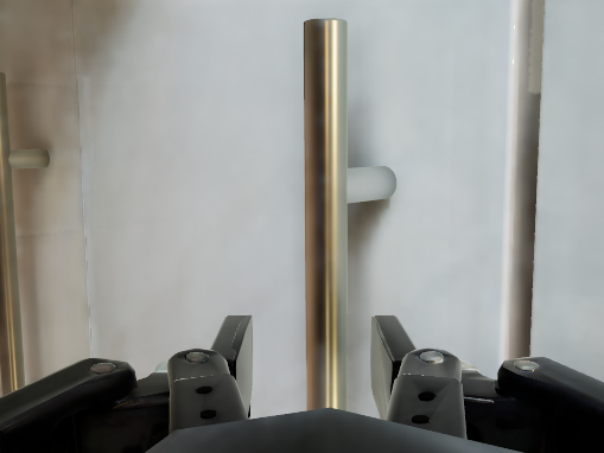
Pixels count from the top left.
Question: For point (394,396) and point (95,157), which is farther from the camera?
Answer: The more distant is point (95,157).

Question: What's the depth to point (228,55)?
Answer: About 25.7cm.

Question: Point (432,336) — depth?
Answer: Around 20.3cm.

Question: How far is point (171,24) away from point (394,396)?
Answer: That's roughly 21.3cm.

